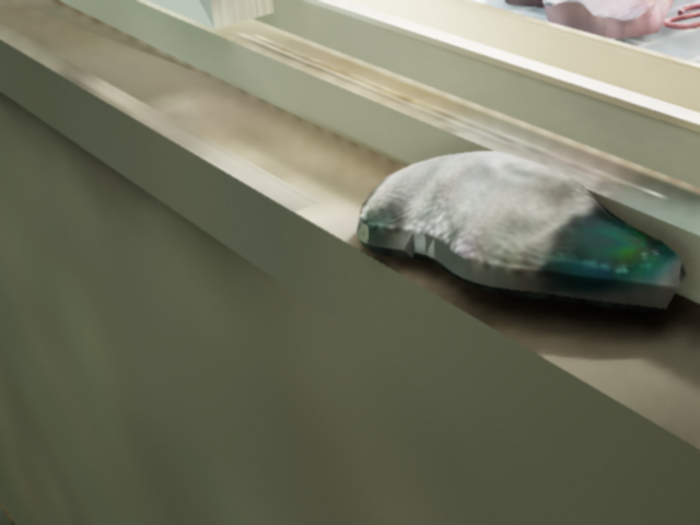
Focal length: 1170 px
How far is the point at [10, 521] located from the pink wire hanger at [675, 26]? [millimetres] Digits only. 1215
distance from the point at [48, 413] to the point at [640, 256]? [millimetres] Digits only. 852
Estimate the depth separation of the point at [101, 268] relative to the pink wire hanger at [675, 26]. [millimetres] Digits only. 161
What's the z-distance of the point at [228, 380] from the camera? [millimetres] Digits only. 721
